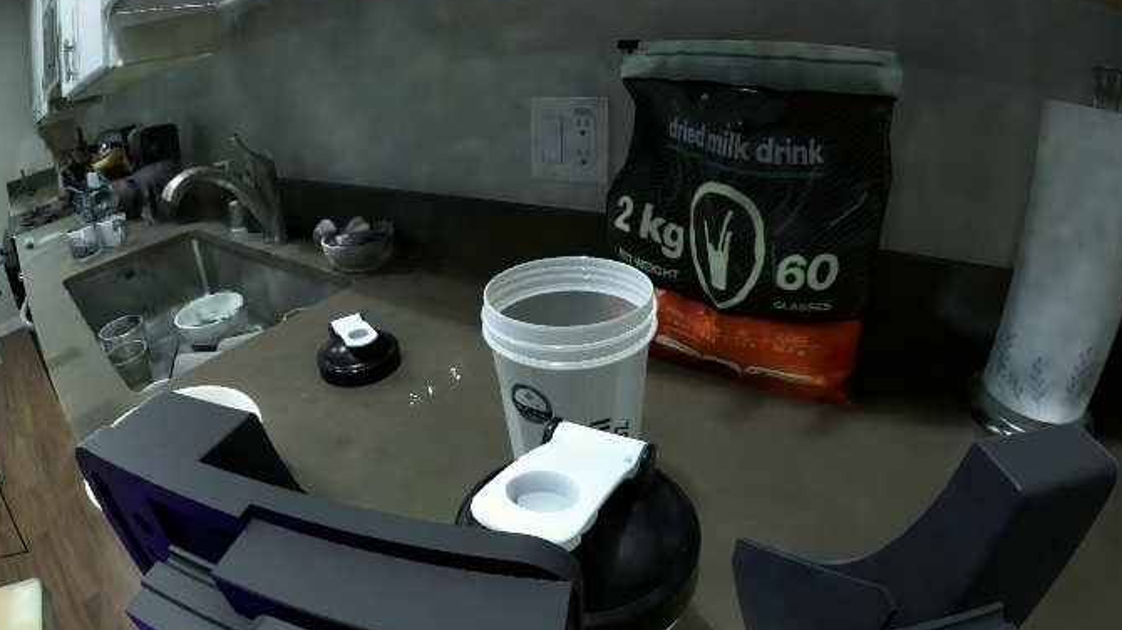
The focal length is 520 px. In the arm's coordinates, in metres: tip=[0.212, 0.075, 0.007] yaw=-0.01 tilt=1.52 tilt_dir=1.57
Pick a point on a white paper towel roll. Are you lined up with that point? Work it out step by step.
White paper towel roll: pixel (1104, 161)
Where the gripper would land if it went straight down: (613, 575)
Error right in the picture: about 0.378 m
Error up in the picture: about 0.199 m
Picture right, in the arm's axes = (cos(yaw), sin(yaw)) = (cos(-0.01), sin(-0.01)) = (1.000, -0.010)
Picture up, in the arm's axes = (-sin(yaw), cos(yaw)) = (0.010, 1.000)
Move = error right * picture right + error up * picture up = 0.378 * (1.000, -0.010) + 0.199 * (0.010, 1.000) = (0.380, 0.195) m
Target = tip + move = (0.212, 0.075) + (0.380, 0.195) = (0.592, 0.270) m
Distance to move = sqrt(0.380^2 + 0.195^2) = 0.427 m
Lined up (within 0.02 m)? 0.427 >= 0.02, so no
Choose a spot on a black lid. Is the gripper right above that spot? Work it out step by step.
Black lid: pixel (365, 366)
Where the gripper would land if it went straight down: (613, 575)
Error right in the picture: about -0.265 m
Error up in the picture: about 0.301 m
Picture right, in the arm's axes = (cos(yaw), sin(yaw)) = (cos(-0.01), sin(-0.01)) = (1.000, -0.010)
Picture up, in the arm's axes = (-sin(yaw), cos(yaw)) = (0.010, 1.000)
Move = error right * picture right + error up * picture up = -0.265 * (1.000, -0.010) + 0.301 * (0.010, 1.000) = (-0.262, 0.304) m
Target = tip + move = (0.212, 0.075) + (-0.262, 0.304) = (-0.050, 0.379) m
Distance to move = sqrt((-0.262)^2 + 0.304^2) = 0.401 m
Lined up (within 0.02 m)? 0.401 >= 0.02, so no
